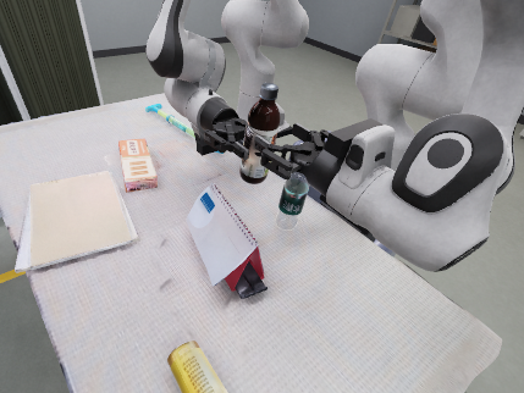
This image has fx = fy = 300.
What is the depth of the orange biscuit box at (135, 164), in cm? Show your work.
Physical size ≈ 8.6 cm
Edge pixels: (122, 166), (152, 162)
Size in the image = √((152 − 122)² + (166 − 162)²) = 30 px
Distance from the camera = focal length × physical size ÷ size in the image = 300 × 8.6 ÷ 30 = 86.0 cm
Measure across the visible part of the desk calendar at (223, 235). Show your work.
Physical size ≈ 21.1 cm
Edge pixels: (204, 190), (240, 276)
Size in the image = √((240 − 204)² + (276 − 190)²) = 93 px
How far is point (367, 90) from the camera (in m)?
0.646
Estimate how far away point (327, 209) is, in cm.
85.4
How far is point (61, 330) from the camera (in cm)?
54.8
